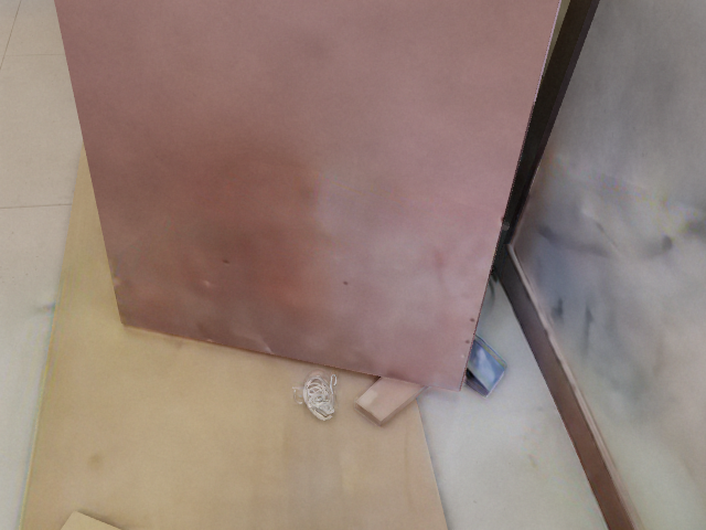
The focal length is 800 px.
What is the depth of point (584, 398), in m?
1.295
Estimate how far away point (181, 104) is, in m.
1.047
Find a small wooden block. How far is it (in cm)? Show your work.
Pixel: (382, 392)
Opposite edges: (377, 379), (402, 409)
Apparent size = √((402 - 377)² + (409 - 379)²) = 39 px
Real size ≈ 6.4 cm
Depth = focal length × real size / apparent size = 800 × 6.4 / 39 = 131.3 cm
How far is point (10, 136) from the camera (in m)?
1.801
